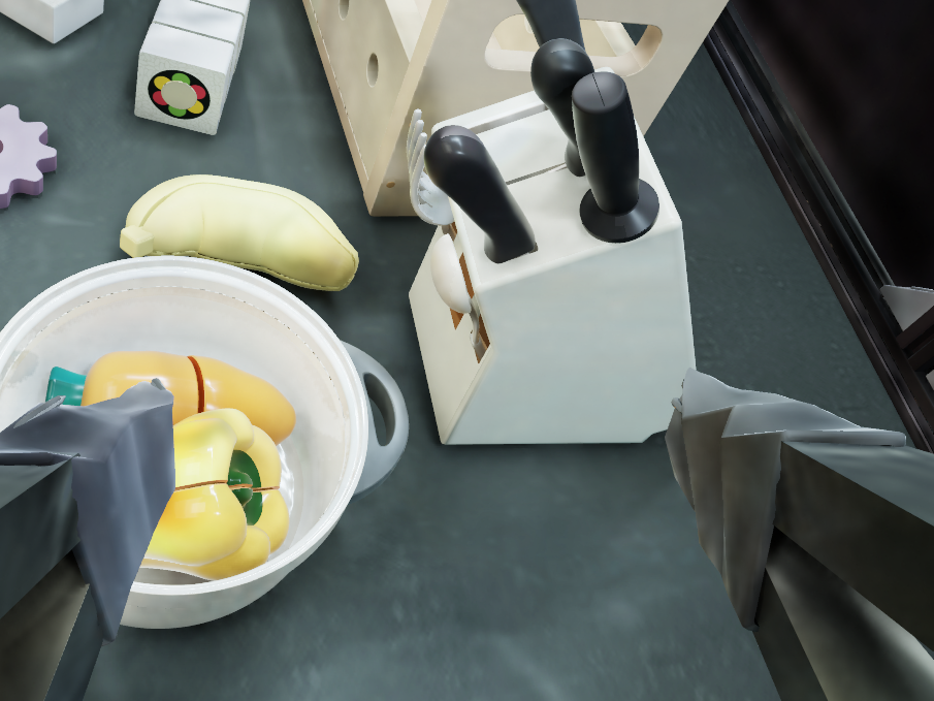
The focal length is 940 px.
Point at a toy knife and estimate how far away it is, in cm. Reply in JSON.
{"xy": [454, 162], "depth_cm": 24.4}
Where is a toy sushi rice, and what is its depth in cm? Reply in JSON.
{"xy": [59, 4], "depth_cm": 43.0}
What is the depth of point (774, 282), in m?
0.49
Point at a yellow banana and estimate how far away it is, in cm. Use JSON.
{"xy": [223, 210], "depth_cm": 36.7}
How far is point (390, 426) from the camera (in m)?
0.32
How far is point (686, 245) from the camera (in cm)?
48.6
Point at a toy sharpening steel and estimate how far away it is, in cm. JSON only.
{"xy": [607, 220], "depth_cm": 27.6}
